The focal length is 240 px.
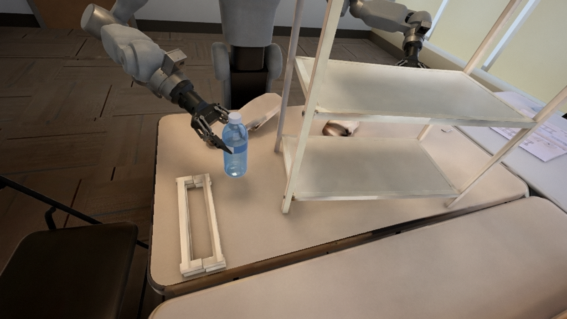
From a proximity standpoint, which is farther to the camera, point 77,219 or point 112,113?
point 112,113

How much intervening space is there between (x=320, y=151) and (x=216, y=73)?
1.693 feet

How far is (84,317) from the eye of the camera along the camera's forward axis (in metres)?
0.673

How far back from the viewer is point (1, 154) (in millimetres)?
1567

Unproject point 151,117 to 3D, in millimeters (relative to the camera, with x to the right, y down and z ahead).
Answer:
(-1132, -363, 2044)

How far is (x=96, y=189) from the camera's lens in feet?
4.848

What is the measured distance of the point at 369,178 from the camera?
0.686 m

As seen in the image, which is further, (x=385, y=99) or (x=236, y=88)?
(x=236, y=88)

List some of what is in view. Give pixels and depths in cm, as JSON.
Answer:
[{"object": "off-white shelf rack", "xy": [360, 177], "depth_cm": 68.4}, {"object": "blue water bottle", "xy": [230, 132], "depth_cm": 55.5}]

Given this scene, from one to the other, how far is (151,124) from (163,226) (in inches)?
65.91

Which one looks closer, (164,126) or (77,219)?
(164,126)

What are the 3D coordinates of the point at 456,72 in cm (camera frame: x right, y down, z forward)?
(49.1, -24.6, 67.7)

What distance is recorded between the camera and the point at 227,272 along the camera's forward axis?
52.4 centimetres

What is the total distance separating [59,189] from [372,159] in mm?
1788

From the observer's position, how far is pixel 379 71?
607 millimetres

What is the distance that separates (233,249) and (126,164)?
4.816ft

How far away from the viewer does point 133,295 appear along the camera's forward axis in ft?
3.644

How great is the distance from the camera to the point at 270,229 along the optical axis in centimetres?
60.8
